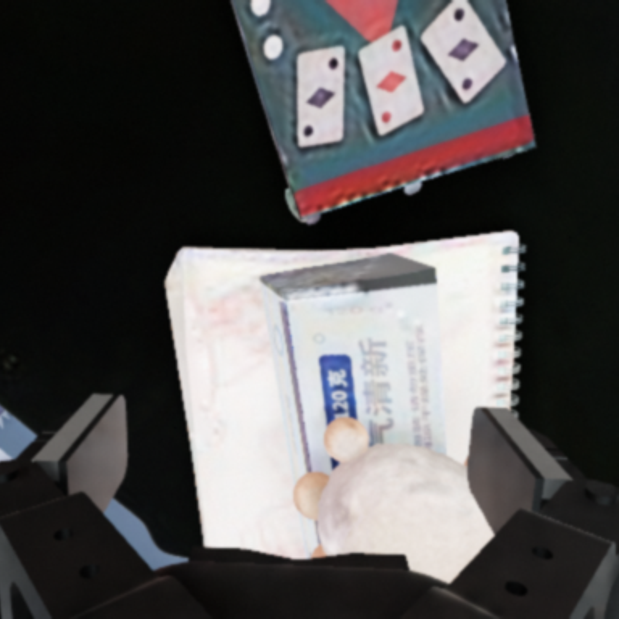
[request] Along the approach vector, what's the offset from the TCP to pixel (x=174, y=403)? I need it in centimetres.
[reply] 12 centimetres
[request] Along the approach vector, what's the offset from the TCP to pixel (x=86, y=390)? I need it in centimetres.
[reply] 12 centimetres
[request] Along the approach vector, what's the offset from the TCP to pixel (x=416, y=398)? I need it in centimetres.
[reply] 8 centimetres
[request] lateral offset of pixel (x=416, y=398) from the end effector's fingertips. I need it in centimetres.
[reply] 5 centimetres right
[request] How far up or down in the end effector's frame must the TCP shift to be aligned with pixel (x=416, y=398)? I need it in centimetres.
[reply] 2 centimetres down
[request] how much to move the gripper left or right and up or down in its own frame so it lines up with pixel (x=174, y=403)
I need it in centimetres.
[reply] 6 centimetres left; 4 centimetres down
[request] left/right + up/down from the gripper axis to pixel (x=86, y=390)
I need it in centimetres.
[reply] 10 centimetres left; 4 centimetres down
